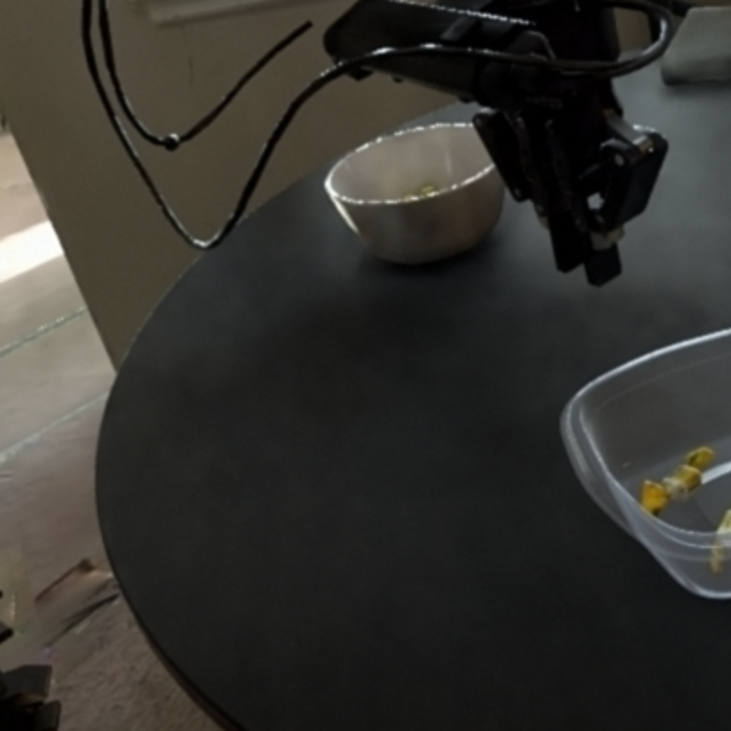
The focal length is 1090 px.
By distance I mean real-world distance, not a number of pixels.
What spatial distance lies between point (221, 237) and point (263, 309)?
1.390ft

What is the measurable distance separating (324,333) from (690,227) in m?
0.308

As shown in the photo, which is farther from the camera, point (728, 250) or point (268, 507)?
point (728, 250)

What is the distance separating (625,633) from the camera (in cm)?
53.9

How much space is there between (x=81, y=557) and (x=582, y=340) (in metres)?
1.401

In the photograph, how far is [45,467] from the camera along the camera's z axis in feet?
7.323

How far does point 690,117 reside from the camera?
3.446ft

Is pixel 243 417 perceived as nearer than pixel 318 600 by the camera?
No

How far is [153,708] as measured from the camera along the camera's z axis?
161.5 centimetres

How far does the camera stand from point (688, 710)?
1.618 feet

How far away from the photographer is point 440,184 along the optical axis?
0.992 metres

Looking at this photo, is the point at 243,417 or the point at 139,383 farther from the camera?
the point at 139,383

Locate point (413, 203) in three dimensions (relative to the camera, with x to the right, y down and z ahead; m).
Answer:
(0.038, -0.127, 0.849)

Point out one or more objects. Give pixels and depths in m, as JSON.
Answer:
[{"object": "sweet", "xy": [674, 482], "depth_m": 0.598}, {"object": "white bowl", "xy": [354, 185], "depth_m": 0.966}]

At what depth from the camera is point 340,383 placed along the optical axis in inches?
31.44

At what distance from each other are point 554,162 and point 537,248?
1.057 ft

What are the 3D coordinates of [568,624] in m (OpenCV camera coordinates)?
(0.102, 0.130, 0.553)

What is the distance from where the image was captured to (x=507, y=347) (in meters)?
0.782
